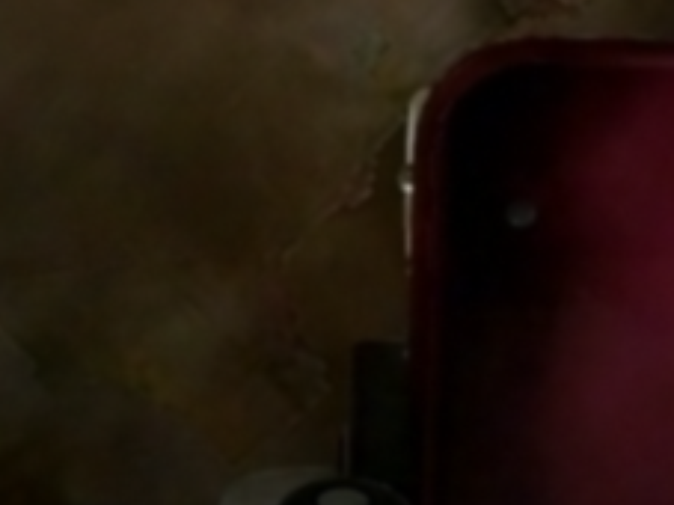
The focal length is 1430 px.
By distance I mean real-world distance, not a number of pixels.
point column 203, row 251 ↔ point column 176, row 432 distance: 2.5 centimetres
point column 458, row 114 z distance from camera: 15.6 centimetres
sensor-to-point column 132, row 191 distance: 18.0 centimetres
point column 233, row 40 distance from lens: 17.4 centimetres
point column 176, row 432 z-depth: 19.4 centimetres
